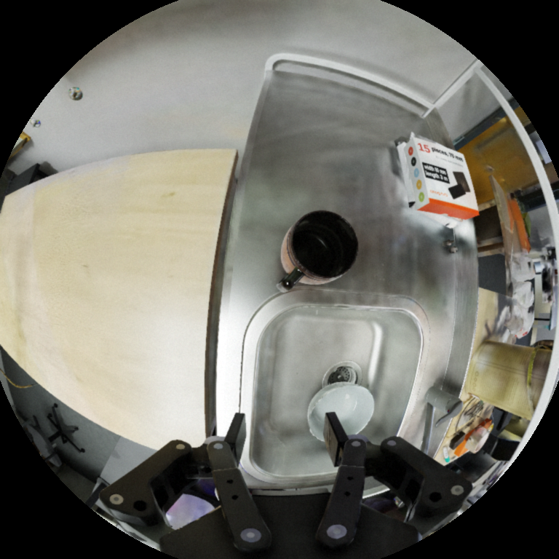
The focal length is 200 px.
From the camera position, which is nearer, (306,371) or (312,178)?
(312,178)

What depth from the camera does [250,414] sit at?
0.310 m

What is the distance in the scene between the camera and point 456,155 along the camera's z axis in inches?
11.29

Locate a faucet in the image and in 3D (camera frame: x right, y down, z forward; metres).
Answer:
(430, 421), at (0.344, 0.322, 0.295)

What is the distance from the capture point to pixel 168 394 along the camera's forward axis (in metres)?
0.296

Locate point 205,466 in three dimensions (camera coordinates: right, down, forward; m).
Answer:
(-0.037, 0.094, 0.067)

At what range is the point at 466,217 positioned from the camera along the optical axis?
32.3 centimetres

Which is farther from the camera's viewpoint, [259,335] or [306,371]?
[306,371]

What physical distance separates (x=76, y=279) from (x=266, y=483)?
62.4cm

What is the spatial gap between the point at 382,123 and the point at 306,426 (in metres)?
0.850

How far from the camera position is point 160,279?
310 millimetres

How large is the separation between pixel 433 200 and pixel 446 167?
4.36 inches

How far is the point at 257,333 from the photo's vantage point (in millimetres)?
321

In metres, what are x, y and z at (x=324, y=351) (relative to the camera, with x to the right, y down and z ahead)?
(0.114, 0.179, 0.482)

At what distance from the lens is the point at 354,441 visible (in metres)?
0.078

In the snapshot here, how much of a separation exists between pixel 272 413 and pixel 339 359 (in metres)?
0.227

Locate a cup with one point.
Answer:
[318, 234]

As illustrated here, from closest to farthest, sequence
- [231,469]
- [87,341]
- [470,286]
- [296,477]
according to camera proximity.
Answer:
1. [231,469]
2. [87,341]
3. [296,477]
4. [470,286]

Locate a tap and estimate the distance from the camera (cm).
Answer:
(440, 399), 29.7 cm

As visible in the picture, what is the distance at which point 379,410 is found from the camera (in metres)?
0.431
